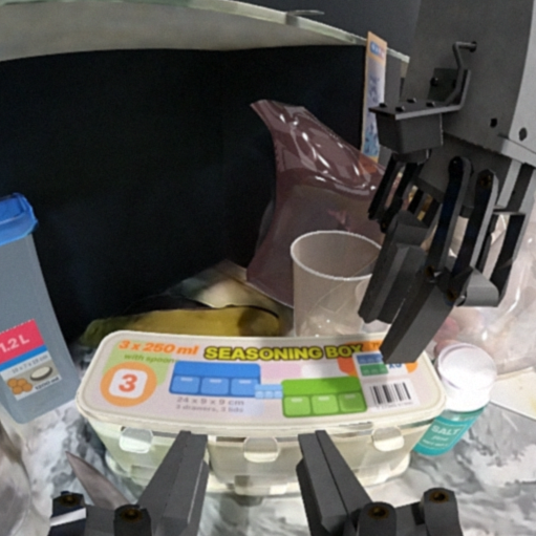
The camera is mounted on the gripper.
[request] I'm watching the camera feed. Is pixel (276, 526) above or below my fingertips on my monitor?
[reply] Pixel (276, 526) appears below the fingertips in the picture.
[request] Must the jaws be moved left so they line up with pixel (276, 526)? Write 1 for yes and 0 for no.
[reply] 0
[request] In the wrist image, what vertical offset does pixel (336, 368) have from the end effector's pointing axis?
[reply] Offset is 0.010 meters up.
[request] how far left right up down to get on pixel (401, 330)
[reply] Go 0.079 meters to the right and 0.048 meters up.
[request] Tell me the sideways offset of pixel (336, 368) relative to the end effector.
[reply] Estimate: 0.059 meters to the right.
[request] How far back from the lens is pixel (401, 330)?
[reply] The depth is 0.158 meters.
